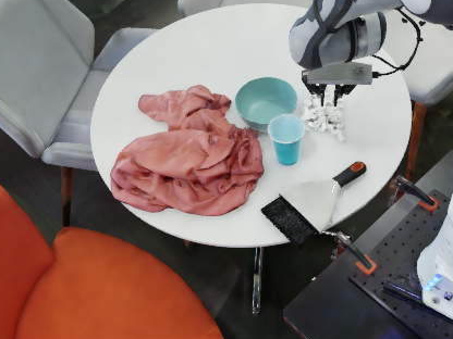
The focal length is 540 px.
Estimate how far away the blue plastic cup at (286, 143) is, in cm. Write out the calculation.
Physical size ≈ 13.6 cm
Opposite edges: (286, 114), (286, 166)
Size in pixels = 166 - 114 = 52 px
Distance = focal length * physical size / size in pixels = 540 * 13.6 / 52 = 141.2 cm
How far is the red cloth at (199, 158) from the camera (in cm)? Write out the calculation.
Physical size ≈ 32.5 cm
Opposite edges: (142, 136), (258, 181)
Size in pixels = sqrt((258 - 142)^2 + (181 - 136)^2) = 124 px
Distance = focal length * physical size / size in pixels = 540 * 32.5 / 124 = 141.5 cm
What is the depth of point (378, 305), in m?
1.078
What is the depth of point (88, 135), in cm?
189.9
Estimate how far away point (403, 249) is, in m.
1.135
